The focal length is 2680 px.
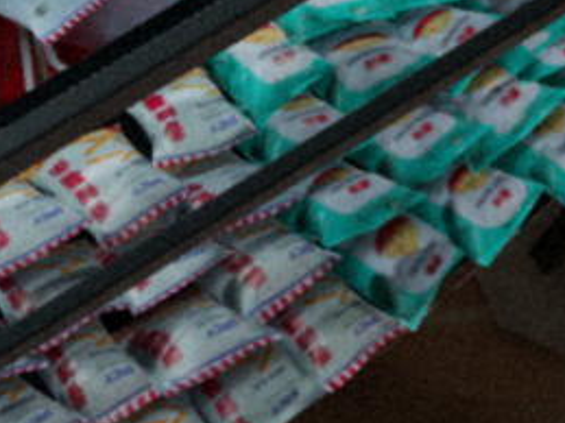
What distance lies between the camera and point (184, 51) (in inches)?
51.19

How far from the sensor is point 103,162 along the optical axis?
2334 millimetres

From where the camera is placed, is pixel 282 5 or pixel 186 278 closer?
pixel 282 5

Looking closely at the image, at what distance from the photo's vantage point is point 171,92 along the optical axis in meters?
2.38

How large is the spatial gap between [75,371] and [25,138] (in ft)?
3.29

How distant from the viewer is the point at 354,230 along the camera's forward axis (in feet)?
7.61

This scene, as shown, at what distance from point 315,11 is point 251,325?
0.30 m

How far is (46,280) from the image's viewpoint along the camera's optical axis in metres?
2.28

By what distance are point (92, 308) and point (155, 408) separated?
2.087ft

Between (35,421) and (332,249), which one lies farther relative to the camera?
(332,249)

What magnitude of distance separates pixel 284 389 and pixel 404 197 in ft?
0.65

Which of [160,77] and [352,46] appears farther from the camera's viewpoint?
[352,46]

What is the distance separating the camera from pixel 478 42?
1750 mm

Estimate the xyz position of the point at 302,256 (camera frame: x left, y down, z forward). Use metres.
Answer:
(-0.017, 0.039, 2.315)

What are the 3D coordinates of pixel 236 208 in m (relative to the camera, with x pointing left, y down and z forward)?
(0.029, -0.002, 1.676)

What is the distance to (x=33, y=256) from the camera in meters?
2.25

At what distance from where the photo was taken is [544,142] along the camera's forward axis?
2.41 m

